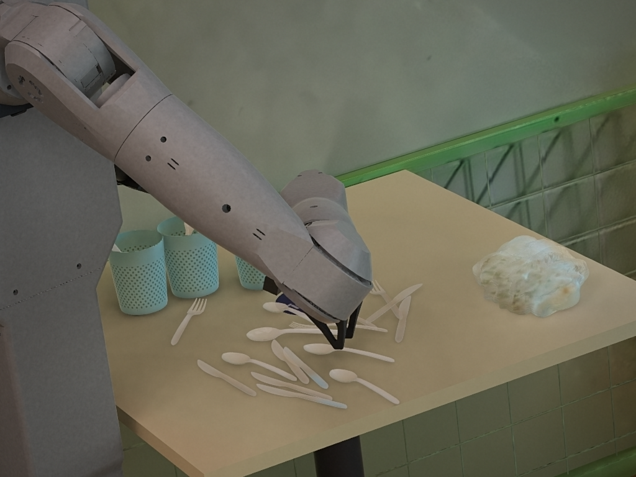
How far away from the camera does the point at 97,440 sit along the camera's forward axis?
3.435 m

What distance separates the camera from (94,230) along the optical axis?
335.3cm

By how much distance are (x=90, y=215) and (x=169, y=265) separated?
52.7 centimetres

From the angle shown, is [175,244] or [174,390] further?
[175,244]

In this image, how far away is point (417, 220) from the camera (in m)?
4.072

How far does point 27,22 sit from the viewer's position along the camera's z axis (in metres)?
3.094

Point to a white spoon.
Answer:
(341,377)

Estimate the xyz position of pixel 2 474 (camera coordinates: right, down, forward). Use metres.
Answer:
(-0.438, 0.327, 3.437)

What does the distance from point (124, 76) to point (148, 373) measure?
68.2cm

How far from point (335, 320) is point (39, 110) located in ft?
1.503

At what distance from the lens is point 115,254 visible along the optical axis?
12.451ft

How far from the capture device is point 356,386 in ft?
11.503

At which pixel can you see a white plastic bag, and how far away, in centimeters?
(513, 267), 371.1 centimeters

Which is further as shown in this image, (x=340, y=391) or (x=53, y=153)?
(x=340, y=391)

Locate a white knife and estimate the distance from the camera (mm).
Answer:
[403, 304], 3752 mm

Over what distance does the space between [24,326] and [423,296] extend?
0.723 meters

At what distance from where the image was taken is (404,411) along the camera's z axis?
11.298 feet

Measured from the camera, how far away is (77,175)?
3315mm

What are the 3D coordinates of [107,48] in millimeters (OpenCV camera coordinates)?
(-262, -237, 3075)

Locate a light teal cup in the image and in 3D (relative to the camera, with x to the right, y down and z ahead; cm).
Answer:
[142,263], at (-26.9, 3.8, 379.5)

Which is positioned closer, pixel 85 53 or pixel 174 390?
pixel 85 53
